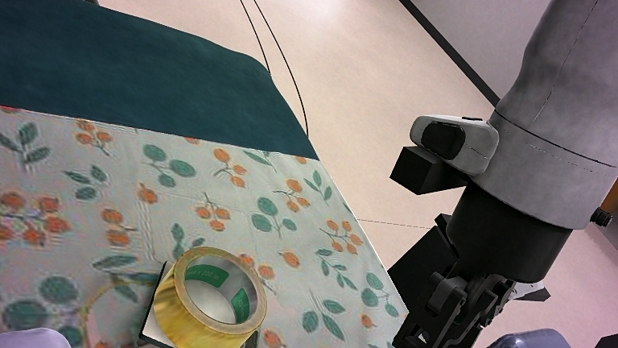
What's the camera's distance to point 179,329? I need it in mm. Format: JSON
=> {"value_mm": 514}
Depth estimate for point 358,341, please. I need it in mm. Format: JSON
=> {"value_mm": 701}
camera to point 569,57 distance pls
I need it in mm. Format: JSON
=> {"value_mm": 333}
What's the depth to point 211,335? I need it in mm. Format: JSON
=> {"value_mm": 509}
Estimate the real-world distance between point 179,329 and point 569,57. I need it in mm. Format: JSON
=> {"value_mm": 383}
